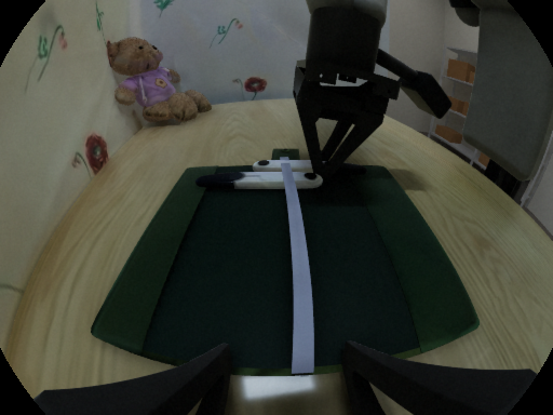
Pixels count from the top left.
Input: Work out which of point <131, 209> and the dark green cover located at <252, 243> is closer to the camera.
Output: The dark green cover located at <252, 243>.
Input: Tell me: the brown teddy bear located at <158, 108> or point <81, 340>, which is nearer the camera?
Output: Point <81, 340>.
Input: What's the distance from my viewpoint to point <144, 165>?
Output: 0.24 m.
